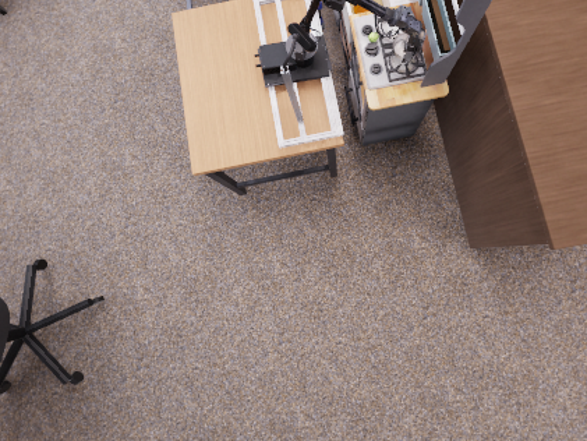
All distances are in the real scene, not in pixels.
From the spot at (187, 243) to the spot at (547, 14) it is 1.74 meters.
The depth of the spot at (45, 324) is 1.71 meters.
The spot at (318, 364) has a depth from the camera of 1.61 meters.
In this image, the depth of the spot at (187, 243) is roughly 1.77 meters.
The extra depth of the spot at (155, 108) over the spot at (385, 134) is 0.31 meters.
The estimated depth of the spot at (209, 113) from the camera is 1.25 meters.
In camera coordinates, the spot at (547, 14) has a depth of 0.96 meters.
